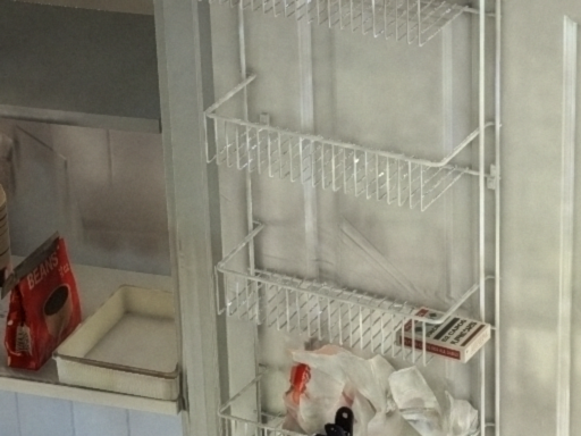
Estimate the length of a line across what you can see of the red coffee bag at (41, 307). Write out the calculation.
True span: about 14.8 cm
Edges: (37, 248), (45, 363)
Span in pixels = sqrt((45 - 37)^2 + (363 - 248)^2) = 115 px
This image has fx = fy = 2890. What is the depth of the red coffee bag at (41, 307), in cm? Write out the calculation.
Distance from the camera = focal length * true span / span in pixels = 2890 * 14.8 / 115 = 371.9 cm
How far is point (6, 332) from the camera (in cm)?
362.3
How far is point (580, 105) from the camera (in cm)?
309.6
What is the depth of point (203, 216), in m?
3.417
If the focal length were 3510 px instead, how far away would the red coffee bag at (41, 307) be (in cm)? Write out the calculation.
Distance from the camera = focal length * true span / span in pixels = 3510 * 14.8 / 115 = 451.7 cm
